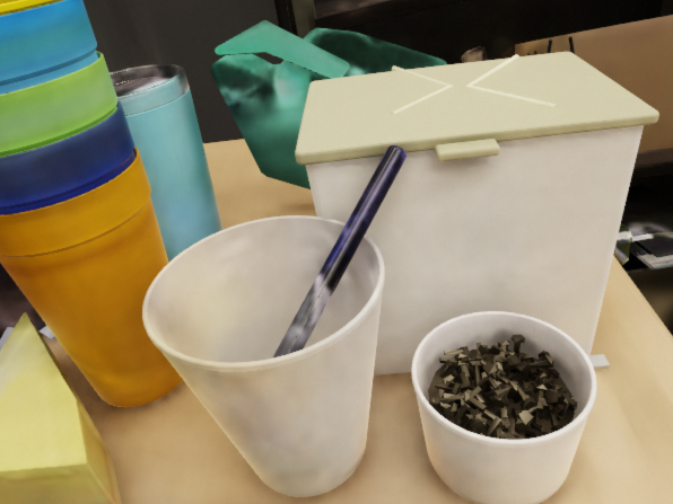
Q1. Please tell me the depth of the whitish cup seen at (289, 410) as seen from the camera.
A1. I'd say 0.201 meters.

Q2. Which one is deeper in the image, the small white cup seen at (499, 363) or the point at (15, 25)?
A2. The small white cup seen at (499, 363), I'd say.

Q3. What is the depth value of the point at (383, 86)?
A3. 0.297 meters or so.

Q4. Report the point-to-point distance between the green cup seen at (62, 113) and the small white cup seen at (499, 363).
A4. Roughly 0.231 meters in a straight line.

